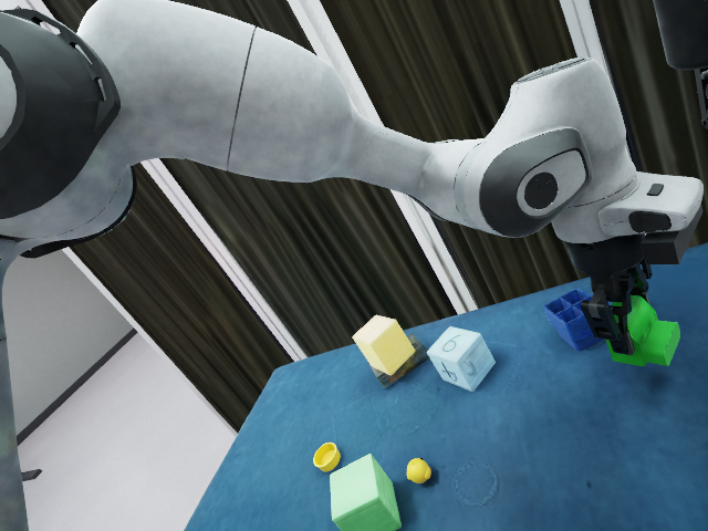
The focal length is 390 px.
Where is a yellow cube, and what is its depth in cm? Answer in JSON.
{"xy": [394, 350], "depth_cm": 73.9}
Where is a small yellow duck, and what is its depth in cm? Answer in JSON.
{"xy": [416, 474], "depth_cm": 54.4}
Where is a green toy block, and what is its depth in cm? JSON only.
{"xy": [651, 335], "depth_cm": 47.5}
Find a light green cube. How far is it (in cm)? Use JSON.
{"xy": [360, 500], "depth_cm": 50.4}
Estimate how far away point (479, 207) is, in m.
0.359
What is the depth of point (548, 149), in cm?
33.7
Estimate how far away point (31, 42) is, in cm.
19.1
